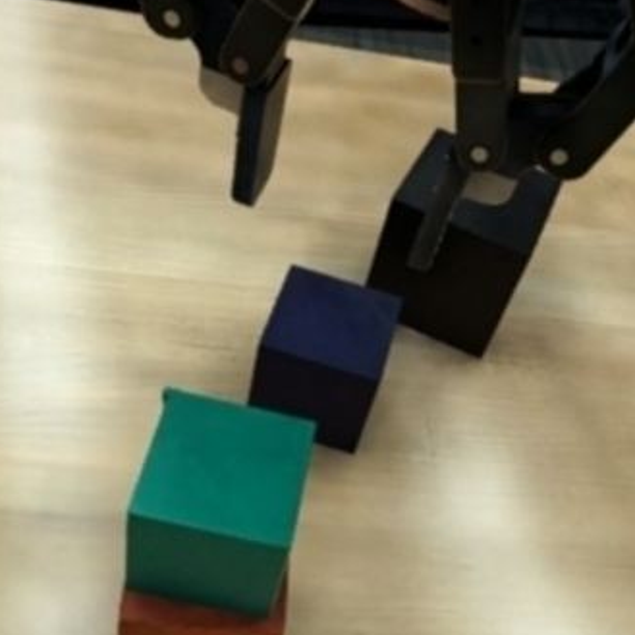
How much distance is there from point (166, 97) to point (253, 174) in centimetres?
30.4

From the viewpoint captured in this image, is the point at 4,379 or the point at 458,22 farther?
the point at 4,379

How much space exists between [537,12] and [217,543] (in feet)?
2.017

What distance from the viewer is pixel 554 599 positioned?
13.53 inches

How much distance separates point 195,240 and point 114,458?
137mm

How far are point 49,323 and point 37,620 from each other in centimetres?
14.0

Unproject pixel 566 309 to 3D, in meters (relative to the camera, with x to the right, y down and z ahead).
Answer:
(0.132, -0.003, 0.467)

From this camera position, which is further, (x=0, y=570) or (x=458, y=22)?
(x=0, y=570)

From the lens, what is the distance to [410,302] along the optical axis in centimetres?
42.5

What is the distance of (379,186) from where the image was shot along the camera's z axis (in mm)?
511

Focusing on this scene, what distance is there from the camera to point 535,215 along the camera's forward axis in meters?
0.402

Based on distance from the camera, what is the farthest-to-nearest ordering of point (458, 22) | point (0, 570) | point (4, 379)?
point (4, 379) → point (0, 570) → point (458, 22)

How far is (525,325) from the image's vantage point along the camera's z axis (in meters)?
0.453

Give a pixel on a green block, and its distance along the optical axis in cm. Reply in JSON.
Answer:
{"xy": [238, 552], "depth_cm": 23.8}

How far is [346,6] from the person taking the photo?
693 millimetres

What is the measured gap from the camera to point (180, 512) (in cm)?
23.4

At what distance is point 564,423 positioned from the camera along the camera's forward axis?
41.0cm

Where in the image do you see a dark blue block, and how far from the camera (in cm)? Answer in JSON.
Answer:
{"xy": [344, 334], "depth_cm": 35.5}

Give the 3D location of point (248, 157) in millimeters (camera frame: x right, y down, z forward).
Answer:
(-18, -42, 246)
